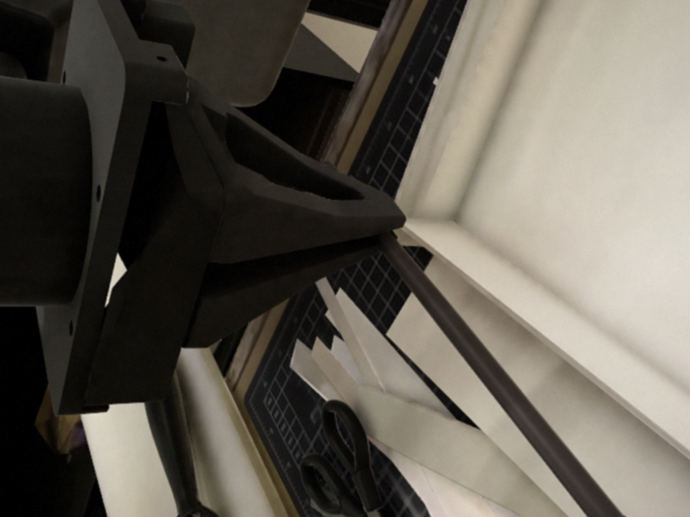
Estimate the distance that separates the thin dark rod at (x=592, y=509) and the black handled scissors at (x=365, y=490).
8.1 in.

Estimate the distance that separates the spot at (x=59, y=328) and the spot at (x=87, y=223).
1.6 in.

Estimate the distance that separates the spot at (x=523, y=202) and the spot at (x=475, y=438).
3.9 in.

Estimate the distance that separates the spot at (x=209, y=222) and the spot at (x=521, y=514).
7.3 in.

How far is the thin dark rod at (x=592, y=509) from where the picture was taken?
6.9 in.

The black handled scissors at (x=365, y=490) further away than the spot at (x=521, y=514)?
Yes.

